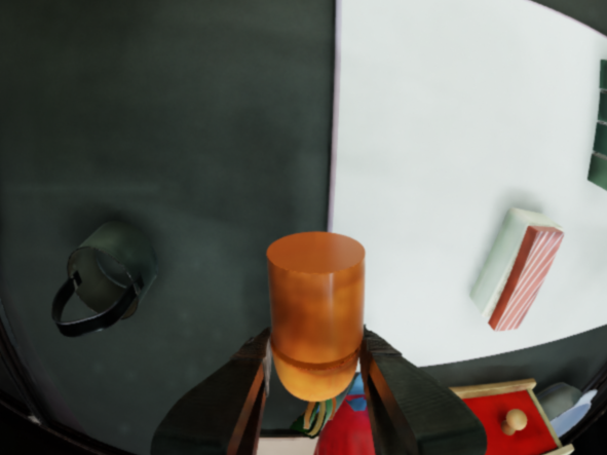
> State how much farther from the camera point [280, 434] is than the toy salmon slice at pixel [532, 247].
Roughly 0.147 m.
> Please determine how far apart the striped toy block at pixel [491, 290] and the hollow cylinder at pixel [113, 242] are.
Somewhere around 0.234 m.
> how far apart point [236, 11] and the toy salmon slice at pixel [532, 247]
Close to 0.205 m.
> Which is farther away in this picture, point [288, 416] or the hollow cylinder at pixel [113, 242]?
Point [288, 416] is further.
> What's nearer the camera in this picture, point [437, 83] or the striped toy block at pixel [491, 290]?
Looks like point [437, 83].
> What's farther from the viewpoint: point [236, 11] or point [203, 276]?
I'd go with point [203, 276].
